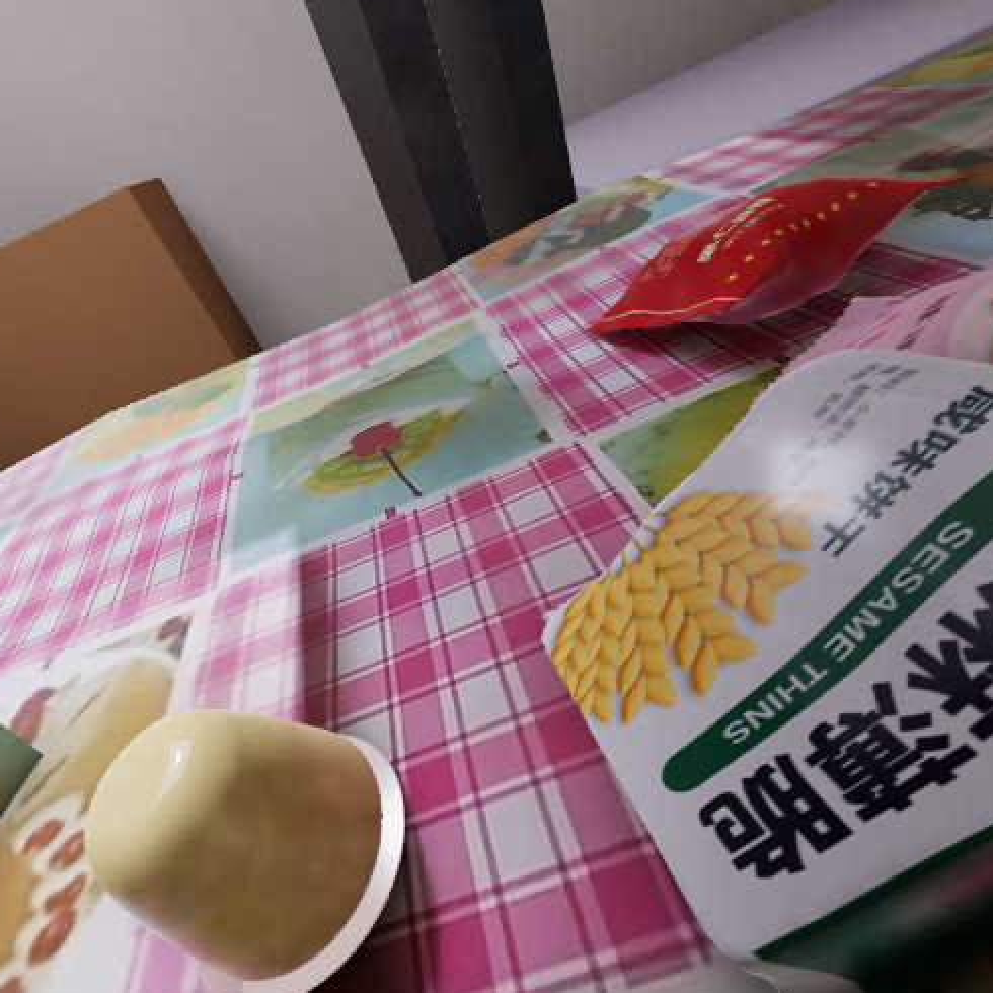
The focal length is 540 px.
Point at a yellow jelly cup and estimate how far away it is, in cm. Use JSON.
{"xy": [276, 892], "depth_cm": 7.6}
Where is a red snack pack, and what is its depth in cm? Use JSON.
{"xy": [740, 248], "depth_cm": 15.3}
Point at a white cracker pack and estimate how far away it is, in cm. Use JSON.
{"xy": [878, 629], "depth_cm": 5.6}
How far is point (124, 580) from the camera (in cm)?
20.0
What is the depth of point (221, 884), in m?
0.072
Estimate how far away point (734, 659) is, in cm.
6.7
